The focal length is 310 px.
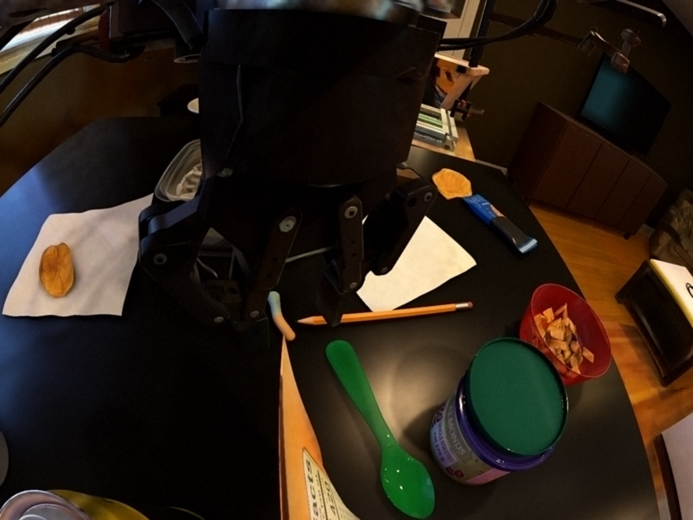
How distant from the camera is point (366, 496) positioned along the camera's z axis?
172mm

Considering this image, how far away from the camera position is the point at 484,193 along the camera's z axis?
523 millimetres

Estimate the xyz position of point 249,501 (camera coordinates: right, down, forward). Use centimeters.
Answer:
(-6.3, 15.8, 15.6)

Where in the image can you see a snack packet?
(512, 236)

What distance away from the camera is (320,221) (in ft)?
0.422

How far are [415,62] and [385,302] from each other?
246mm

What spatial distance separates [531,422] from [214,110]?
233 mm

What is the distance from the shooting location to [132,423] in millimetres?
170

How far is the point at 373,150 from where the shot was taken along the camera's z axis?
8.1 centimetres

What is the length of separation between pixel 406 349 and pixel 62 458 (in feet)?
1.003

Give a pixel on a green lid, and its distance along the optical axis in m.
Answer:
(530, 388), 0.180 m

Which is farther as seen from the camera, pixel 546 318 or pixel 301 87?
pixel 546 318

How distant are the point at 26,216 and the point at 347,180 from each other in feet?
1.639

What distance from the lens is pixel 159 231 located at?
98 millimetres

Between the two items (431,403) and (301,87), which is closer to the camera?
(301,87)

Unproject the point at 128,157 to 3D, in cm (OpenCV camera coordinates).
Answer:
(-36.2, -16.9, 41.2)

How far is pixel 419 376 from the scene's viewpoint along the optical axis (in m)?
0.249

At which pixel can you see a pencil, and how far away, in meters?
(456, 307), 0.304 meters

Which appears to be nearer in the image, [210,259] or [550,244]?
[210,259]

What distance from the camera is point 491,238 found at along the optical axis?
16.64 inches

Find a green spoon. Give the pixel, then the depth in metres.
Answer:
(414, 498), 0.171 metres
